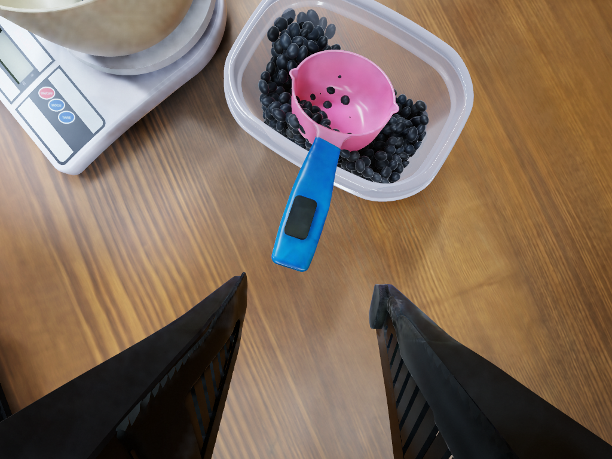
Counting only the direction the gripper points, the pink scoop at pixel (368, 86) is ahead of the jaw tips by 17 cm.
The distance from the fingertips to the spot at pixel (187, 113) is 23 cm.
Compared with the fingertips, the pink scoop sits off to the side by 4 cm right.
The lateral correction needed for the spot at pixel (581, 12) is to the right.
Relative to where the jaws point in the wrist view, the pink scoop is 6 cm up.
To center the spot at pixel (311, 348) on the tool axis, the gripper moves 0 cm right and 14 cm down.
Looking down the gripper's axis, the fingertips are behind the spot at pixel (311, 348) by 8 cm.
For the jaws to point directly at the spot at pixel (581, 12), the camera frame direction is up.
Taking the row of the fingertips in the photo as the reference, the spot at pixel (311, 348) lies below it.
